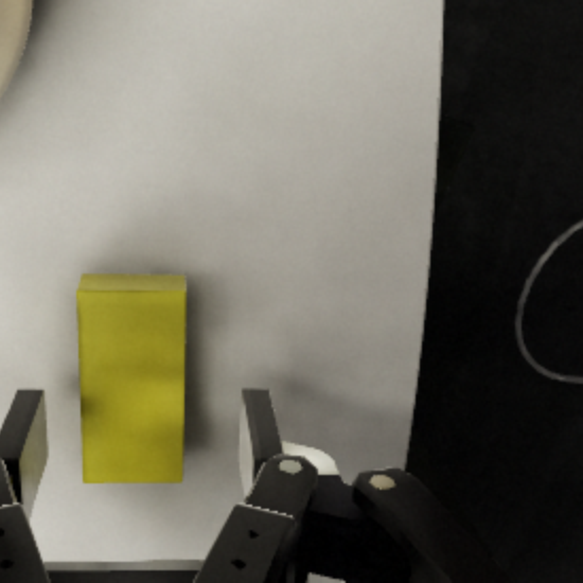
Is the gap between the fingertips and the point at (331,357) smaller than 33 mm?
no
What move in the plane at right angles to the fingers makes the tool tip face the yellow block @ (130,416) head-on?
Approximately 4 mm left and 3 mm down.
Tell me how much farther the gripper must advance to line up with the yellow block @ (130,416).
It's 5 mm.
